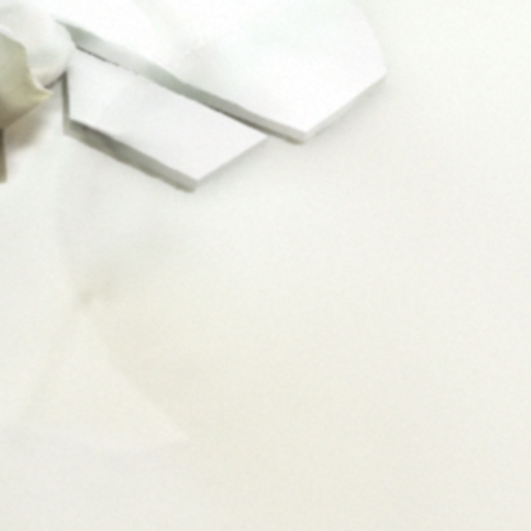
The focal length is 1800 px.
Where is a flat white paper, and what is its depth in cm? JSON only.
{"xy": [167, 129], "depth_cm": 49.9}
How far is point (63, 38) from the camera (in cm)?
51.5
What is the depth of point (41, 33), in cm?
50.0
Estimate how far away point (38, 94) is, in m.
0.466
